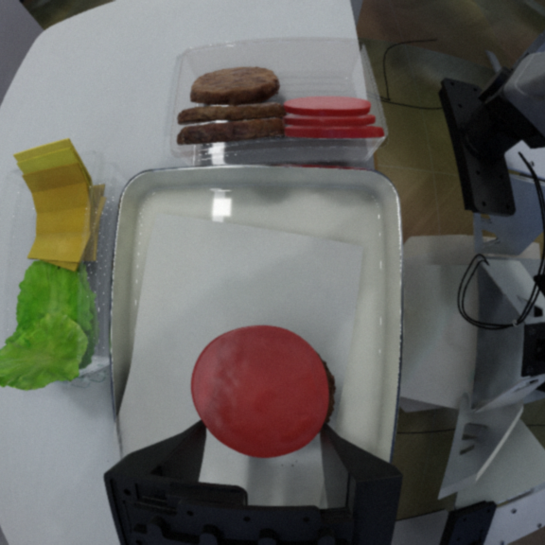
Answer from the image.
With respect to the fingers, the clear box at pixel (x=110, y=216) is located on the left.
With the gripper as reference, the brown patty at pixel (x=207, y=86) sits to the left.
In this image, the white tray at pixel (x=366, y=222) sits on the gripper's right.
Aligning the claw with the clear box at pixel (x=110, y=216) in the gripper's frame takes 13.6 centimetres left and 15.5 centimetres up.
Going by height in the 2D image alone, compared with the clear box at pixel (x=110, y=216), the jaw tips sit lower.
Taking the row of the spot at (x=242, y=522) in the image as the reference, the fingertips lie above it.
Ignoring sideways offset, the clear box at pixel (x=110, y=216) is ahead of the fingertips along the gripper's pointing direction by 3.2 centimetres.
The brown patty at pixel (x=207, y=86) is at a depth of 23.9 centimetres.
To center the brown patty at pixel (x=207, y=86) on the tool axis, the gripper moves 5.8 centimetres left and 28.2 centimetres up.
